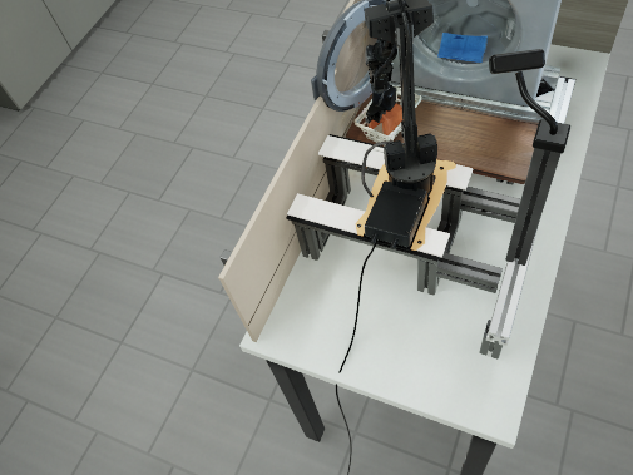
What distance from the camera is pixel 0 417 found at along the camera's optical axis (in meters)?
2.127

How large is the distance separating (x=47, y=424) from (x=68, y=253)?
69.8 centimetres

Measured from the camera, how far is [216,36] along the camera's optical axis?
3.114 metres

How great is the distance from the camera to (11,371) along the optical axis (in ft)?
7.284

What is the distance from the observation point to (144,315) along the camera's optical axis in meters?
2.278

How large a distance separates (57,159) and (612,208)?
2.357 m

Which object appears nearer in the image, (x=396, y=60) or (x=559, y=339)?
(x=396, y=60)

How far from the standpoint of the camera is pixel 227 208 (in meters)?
2.502

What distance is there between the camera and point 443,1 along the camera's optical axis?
139.1cm

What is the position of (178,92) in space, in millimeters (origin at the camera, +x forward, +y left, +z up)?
(2923, 662, 698)

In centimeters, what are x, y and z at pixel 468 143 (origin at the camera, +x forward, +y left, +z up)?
(141.5, -35.3, 21.9)

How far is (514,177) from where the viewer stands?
1346mm

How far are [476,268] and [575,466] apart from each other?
977 millimetres

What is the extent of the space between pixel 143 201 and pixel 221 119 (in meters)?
0.528

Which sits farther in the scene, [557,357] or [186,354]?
[186,354]

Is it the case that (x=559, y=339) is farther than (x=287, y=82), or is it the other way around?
(x=287, y=82)

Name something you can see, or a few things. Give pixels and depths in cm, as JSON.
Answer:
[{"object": "blue cloth", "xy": [460, 44], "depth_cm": 140.9}]

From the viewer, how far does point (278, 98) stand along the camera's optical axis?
2.813 metres
